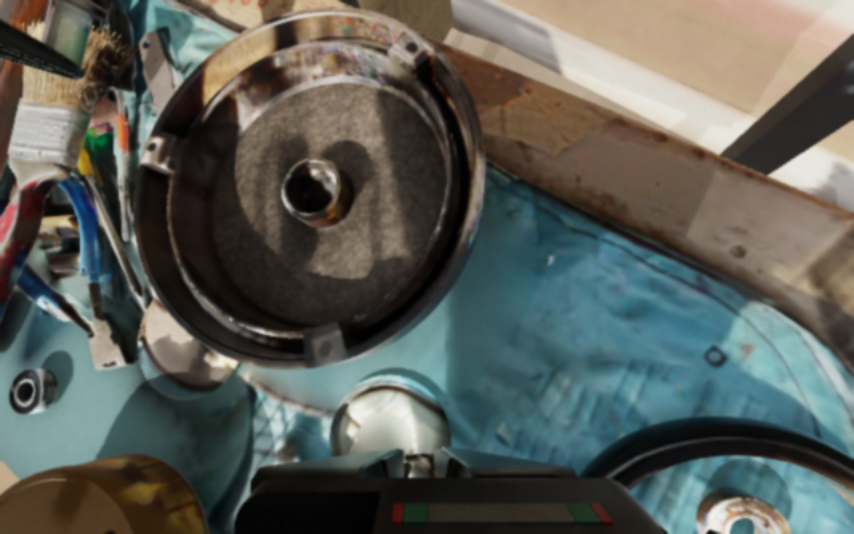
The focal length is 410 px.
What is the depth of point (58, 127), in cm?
26.4
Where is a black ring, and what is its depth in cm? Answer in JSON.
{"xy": [637, 462], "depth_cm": 18.1}
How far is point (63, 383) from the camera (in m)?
0.273
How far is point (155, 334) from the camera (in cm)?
25.9
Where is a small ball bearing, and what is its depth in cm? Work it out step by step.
Location: (23, 398)
Edges: (9, 391), (57, 391)
Size in pixels = 57 − 9 = 48 px
Real size ≈ 3.0 cm
Depth = focal length × real size ÷ size in pixels = 410 × 3.0 ÷ 48 = 25.6 cm
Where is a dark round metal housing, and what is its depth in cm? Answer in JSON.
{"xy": [338, 151], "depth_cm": 24.1}
